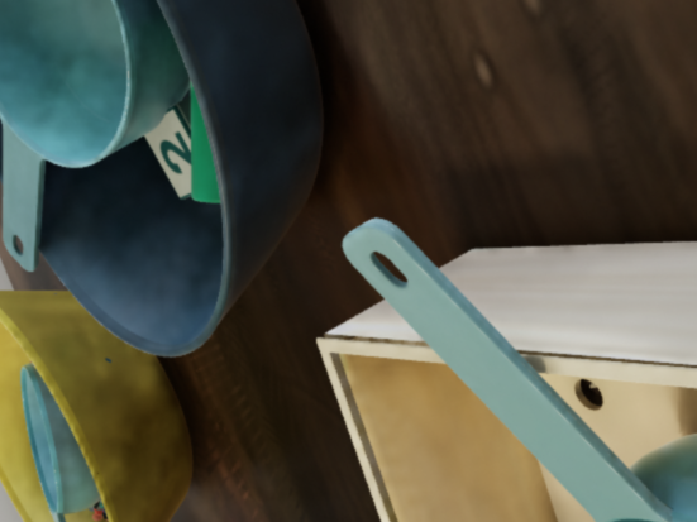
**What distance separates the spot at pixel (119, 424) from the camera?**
50.1 centimetres

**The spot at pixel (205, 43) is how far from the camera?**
28.8 centimetres

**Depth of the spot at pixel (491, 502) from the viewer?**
32.8 centimetres

